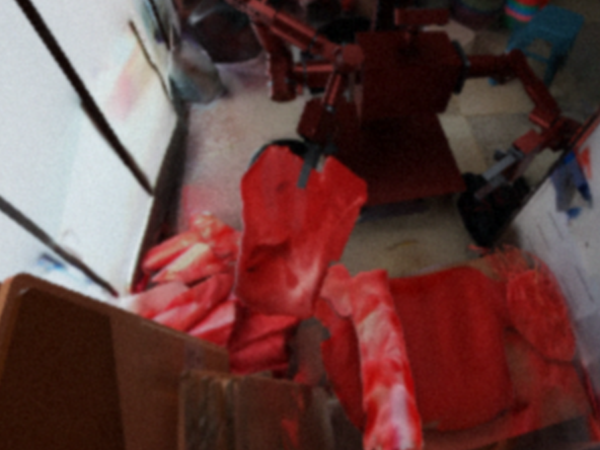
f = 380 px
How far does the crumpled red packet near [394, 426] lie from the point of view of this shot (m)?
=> 0.85
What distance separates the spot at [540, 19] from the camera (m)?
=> 1.60
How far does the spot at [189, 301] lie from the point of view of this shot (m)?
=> 1.40
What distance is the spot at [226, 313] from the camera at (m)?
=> 1.39
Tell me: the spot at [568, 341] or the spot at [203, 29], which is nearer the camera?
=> spot at [568, 341]
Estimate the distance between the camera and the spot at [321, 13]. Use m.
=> 2.33
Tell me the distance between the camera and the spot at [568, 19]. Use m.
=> 1.60
